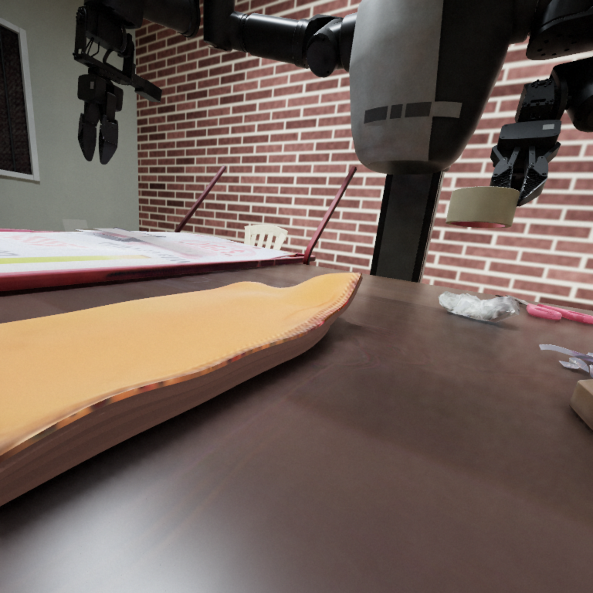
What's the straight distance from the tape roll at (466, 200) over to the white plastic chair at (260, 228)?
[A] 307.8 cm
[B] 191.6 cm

[B]

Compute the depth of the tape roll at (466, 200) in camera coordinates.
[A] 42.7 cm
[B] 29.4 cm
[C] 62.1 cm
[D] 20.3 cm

[A]

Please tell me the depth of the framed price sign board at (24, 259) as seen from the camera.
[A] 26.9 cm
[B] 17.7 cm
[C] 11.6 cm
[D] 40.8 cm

[A]

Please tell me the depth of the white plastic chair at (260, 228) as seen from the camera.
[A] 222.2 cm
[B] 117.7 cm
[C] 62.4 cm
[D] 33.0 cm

[A]

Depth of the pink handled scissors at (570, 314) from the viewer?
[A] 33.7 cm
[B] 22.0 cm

[A]

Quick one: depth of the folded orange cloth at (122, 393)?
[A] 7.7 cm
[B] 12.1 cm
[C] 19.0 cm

[A]

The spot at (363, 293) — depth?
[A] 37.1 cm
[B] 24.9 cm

[A]

